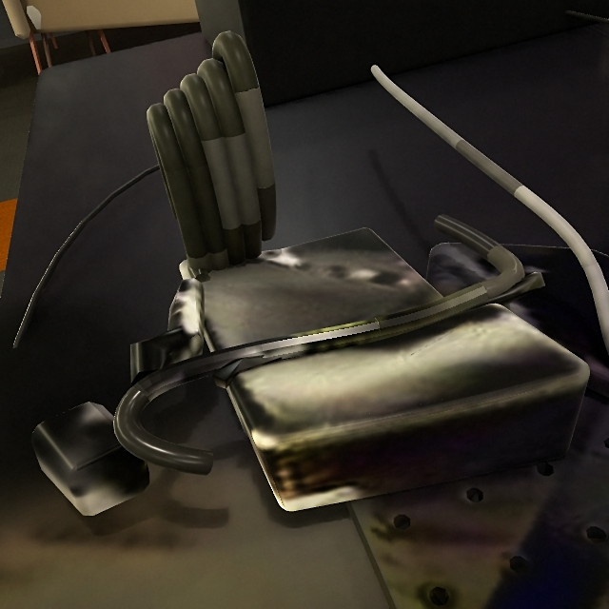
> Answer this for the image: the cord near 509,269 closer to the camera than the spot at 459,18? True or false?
true
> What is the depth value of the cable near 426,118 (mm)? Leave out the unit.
281
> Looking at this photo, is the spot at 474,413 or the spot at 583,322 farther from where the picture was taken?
spot at 583,322
